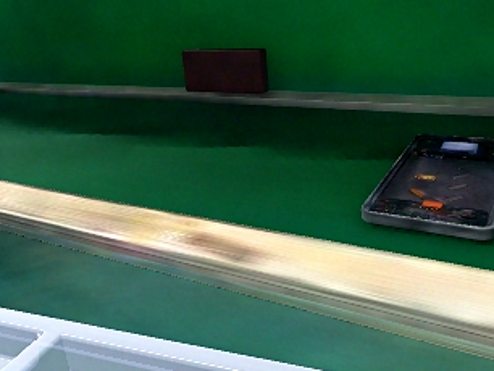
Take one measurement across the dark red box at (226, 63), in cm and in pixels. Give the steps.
True span ≈ 6.3 cm
Endpoints: (226, 48), (226, 91)
Span in the image = 91 - 48 = 43 px
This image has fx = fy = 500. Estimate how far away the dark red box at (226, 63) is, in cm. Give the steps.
Depth = focal length · true span / span in the image = 500 · 6.3 / 43 = 73.3 cm
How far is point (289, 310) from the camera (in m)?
0.229
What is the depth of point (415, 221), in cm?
29.9
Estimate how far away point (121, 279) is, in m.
0.266
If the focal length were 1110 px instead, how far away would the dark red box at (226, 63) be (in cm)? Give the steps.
Depth = focal length · true span / span in the image = 1110 · 6.3 / 43 = 162.6 cm
